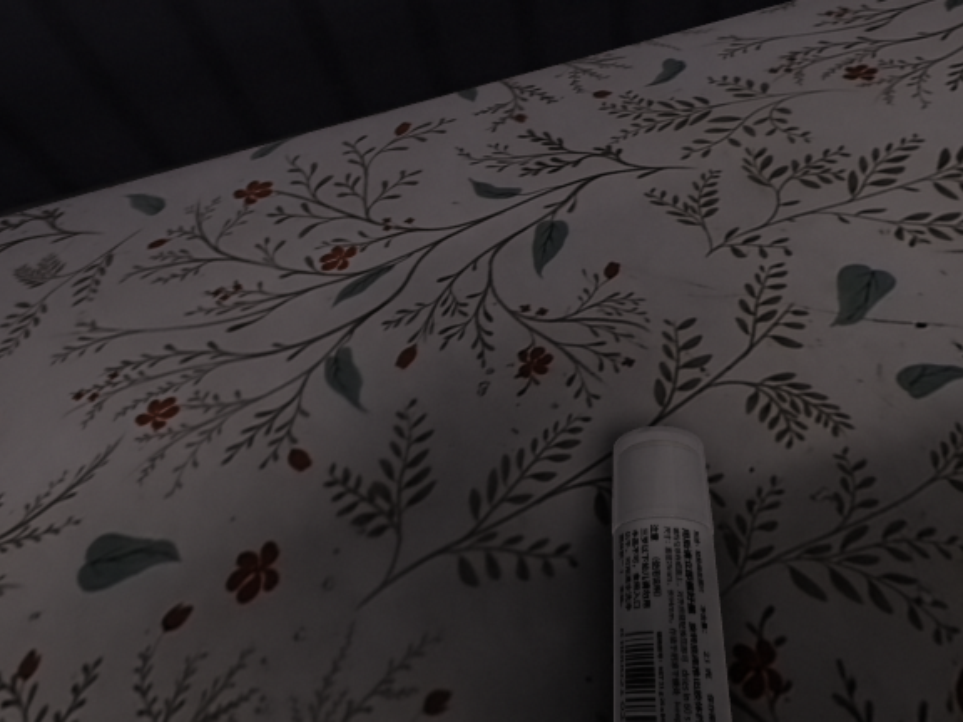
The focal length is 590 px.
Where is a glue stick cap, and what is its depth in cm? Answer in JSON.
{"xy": [646, 485], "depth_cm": 14.9}
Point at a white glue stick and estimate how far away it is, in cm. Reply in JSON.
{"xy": [677, 686], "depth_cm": 12.2}
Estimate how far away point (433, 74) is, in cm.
34.9
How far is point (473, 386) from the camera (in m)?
0.205
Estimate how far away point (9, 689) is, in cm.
16.4
